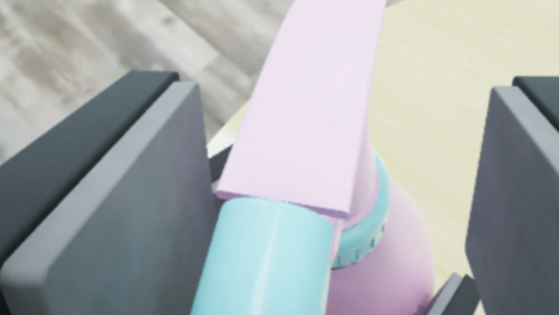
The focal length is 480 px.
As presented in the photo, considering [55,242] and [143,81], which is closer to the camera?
[55,242]

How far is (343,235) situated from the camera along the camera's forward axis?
96 mm

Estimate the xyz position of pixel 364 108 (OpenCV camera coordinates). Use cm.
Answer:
(1.0, -0.6, 5.7)

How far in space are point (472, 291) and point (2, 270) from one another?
12.8cm

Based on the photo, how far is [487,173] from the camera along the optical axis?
60 millimetres

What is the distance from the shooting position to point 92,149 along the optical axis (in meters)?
0.045

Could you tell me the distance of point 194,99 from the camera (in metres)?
0.062

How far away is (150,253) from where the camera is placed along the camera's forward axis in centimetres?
4.9

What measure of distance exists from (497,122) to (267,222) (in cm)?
3.1

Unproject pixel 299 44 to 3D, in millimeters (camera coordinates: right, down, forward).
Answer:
(3, -16, 65)

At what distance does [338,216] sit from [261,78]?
0.84 inches

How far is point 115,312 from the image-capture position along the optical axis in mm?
42

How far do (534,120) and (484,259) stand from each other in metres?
0.021

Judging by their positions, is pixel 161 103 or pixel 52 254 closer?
pixel 52 254

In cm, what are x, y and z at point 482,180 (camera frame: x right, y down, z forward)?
(2.7, 0.3, 6.2)

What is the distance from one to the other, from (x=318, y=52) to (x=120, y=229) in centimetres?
3.5

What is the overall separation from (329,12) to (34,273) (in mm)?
54

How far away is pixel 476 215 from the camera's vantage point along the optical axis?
0.065 meters

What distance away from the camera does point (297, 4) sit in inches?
2.88

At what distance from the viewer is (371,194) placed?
0.313 feet
